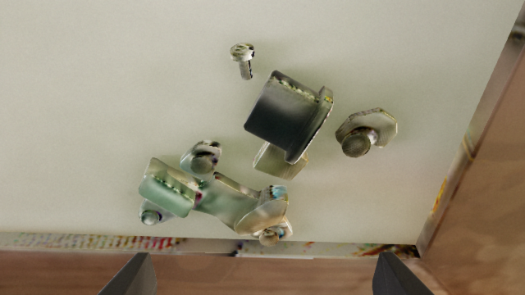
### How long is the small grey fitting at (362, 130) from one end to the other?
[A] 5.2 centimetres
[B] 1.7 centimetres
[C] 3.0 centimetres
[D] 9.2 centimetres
[B]

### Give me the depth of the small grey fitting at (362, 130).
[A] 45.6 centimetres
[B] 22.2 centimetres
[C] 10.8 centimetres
[C]

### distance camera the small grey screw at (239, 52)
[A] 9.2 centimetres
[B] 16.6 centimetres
[A]

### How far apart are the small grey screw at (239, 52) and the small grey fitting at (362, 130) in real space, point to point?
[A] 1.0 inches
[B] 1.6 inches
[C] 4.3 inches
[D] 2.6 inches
[B]

